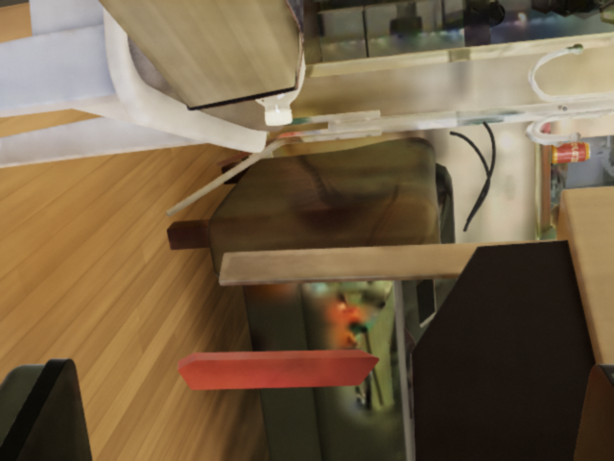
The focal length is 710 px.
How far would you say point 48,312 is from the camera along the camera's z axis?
4.092ft

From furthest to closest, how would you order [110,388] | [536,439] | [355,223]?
[355,223]
[110,388]
[536,439]

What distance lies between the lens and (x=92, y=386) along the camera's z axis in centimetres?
138.5

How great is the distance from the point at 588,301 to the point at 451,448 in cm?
6.9

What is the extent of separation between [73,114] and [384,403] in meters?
1.016

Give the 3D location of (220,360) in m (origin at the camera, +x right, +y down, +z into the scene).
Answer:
(-0.040, 0.060, 0.331)

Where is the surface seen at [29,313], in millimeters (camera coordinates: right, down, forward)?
(-462, 138, 1189)

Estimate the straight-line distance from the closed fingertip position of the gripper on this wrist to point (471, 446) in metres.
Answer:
0.144

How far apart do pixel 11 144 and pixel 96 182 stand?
510mm

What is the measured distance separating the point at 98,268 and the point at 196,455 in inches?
28.49

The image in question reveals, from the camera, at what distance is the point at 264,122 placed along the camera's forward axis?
0.829 m

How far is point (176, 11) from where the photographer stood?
0.111 metres

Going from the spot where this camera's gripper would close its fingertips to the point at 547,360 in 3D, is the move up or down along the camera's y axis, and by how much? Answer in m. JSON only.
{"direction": "down", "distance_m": 0.021}

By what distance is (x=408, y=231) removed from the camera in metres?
1.705

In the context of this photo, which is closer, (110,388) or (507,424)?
(507,424)

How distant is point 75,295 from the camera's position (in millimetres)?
1342

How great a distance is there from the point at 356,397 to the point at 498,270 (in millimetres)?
1592

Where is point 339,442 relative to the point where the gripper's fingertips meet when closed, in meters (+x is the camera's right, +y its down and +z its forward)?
(0.080, 0.528, 1.763)

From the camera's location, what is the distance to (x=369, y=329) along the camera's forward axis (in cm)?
173.7

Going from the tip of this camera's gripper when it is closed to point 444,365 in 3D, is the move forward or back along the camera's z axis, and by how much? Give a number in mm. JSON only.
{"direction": "forward", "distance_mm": 149}

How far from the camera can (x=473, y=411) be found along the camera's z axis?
232 millimetres

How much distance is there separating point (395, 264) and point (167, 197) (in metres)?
1.556

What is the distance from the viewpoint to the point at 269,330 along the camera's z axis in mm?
1788

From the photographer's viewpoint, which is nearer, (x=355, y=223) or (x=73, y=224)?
(x=73, y=224)

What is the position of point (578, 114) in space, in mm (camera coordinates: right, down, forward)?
(665, -283, 1751)

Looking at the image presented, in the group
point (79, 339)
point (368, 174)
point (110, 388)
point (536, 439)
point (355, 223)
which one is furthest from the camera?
point (368, 174)

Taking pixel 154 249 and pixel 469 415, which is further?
pixel 154 249
